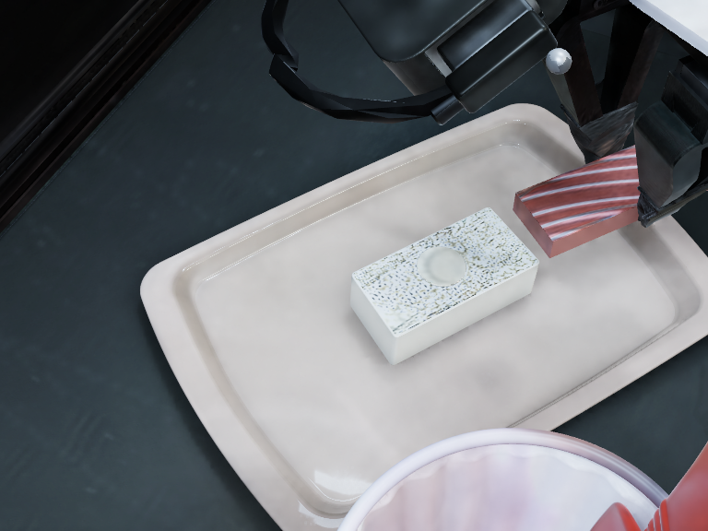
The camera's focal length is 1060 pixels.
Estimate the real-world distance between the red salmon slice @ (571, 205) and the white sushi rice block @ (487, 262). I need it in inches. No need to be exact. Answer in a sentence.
That's roughly 3 inches.
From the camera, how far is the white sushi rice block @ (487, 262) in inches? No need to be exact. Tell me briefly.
Estimated at 17 inches.
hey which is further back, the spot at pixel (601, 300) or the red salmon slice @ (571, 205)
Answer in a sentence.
The spot at pixel (601, 300) sits farther back.
